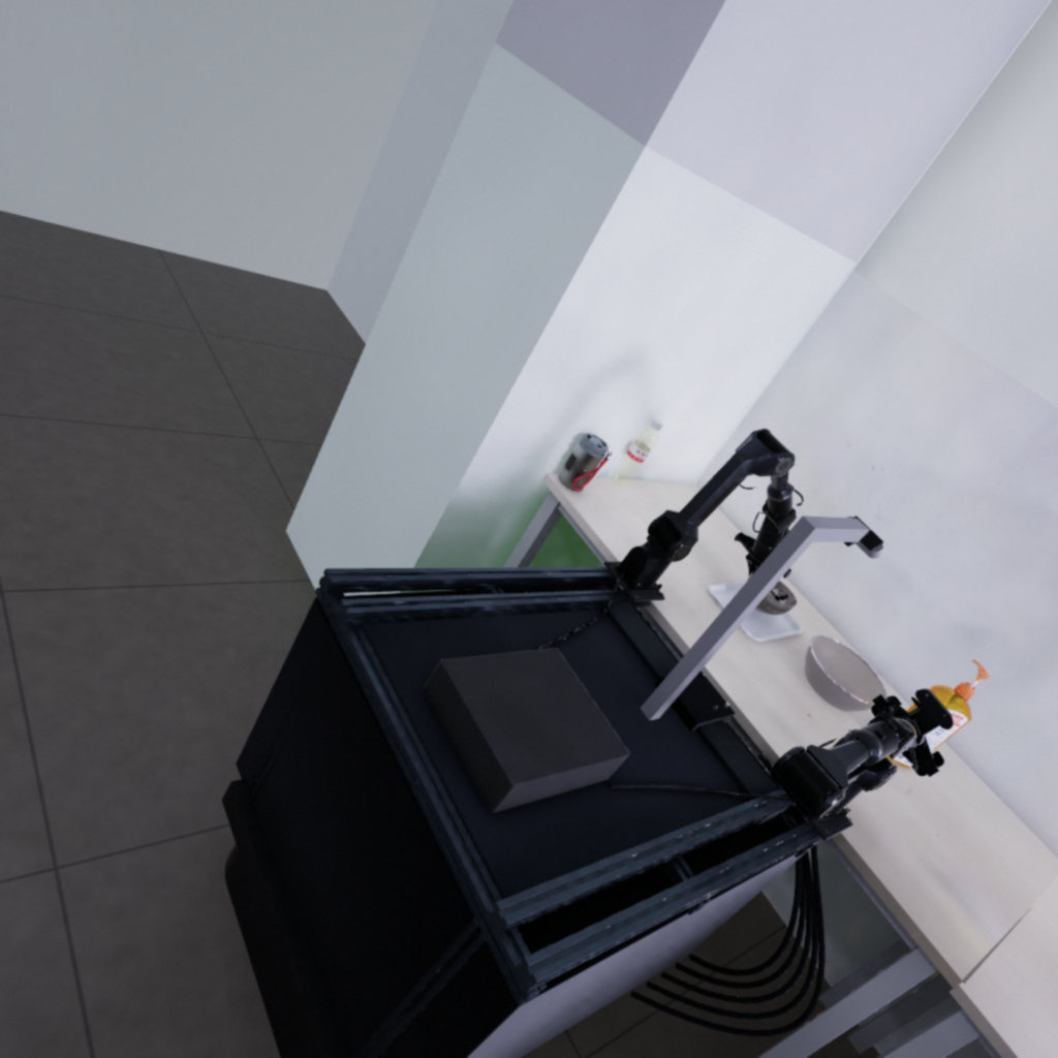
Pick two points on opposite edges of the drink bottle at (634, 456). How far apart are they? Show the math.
Physical size ≈ 22.6 cm
Opposite edges: (615, 486), (659, 420)
Apparent size = √((659 − 615)² + (486 − 420)²) = 79 px
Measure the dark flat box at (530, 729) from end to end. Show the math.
Physical size ≈ 24.2 cm
Opposite edges: (490, 655), (564, 792)
Apparent size = √((564 − 490)² + (792 − 655)²) = 156 px
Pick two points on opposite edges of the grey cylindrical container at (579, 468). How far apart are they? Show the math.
Physical size ≈ 15.7 cm
Opposite edges: (566, 487), (601, 439)
Apparent size = √((601 − 566)² + (487 − 439)²) = 59 px
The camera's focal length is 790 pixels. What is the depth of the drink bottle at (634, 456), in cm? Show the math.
Distance = focal length × physical size ÷ apparent size = 790 × 22.6 ÷ 79 = 226.0 cm
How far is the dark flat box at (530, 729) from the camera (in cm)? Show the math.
Distance = focal length × physical size ÷ apparent size = 790 × 24.2 ÷ 156 = 122.6 cm
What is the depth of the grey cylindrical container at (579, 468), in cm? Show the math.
Distance = focal length × physical size ÷ apparent size = 790 × 15.7 ÷ 59 = 210.2 cm
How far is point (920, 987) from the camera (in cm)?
202.1
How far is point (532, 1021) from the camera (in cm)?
113.1
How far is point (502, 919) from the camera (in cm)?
97.9
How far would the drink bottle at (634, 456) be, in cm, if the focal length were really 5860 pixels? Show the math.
Distance = focal length × physical size ÷ apparent size = 5860 × 22.6 ÷ 79 = 1676.4 cm
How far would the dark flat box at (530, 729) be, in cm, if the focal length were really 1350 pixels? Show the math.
Distance = focal length × physical size ÷ apparent size = 1350 × 24.2 ÷ 156 = 209.4 cm
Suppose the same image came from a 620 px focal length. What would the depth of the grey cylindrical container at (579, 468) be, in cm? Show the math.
Distance = focal length × physical size ÷ apparent size = 620 × 15.7 ÷ 59 = 165.0 cm
